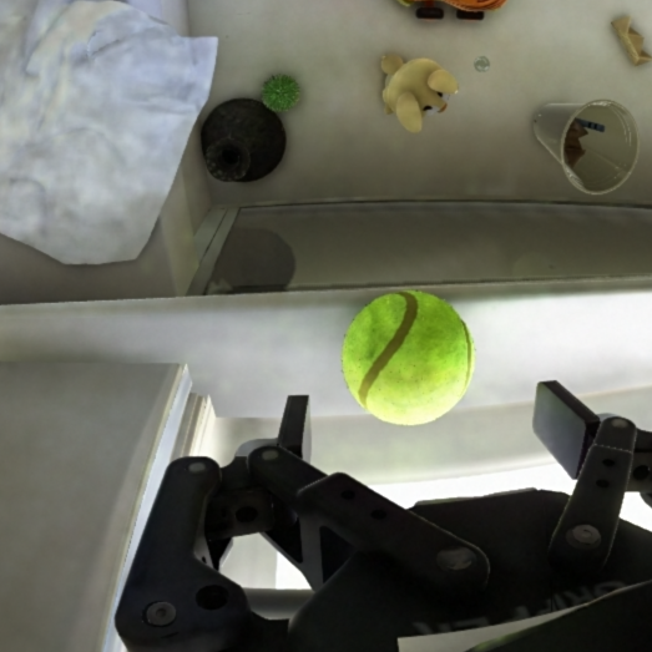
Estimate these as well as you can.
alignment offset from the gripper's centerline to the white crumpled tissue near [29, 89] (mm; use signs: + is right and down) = [-223, -155]
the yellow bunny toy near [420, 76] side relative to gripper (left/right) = right
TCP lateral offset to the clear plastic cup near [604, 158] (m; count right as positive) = 0.254
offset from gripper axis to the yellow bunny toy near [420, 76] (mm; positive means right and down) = [41, -184]
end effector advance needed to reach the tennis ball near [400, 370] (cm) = 1.4
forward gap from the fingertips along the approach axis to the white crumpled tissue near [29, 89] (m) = 0.080
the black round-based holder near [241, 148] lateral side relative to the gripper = left
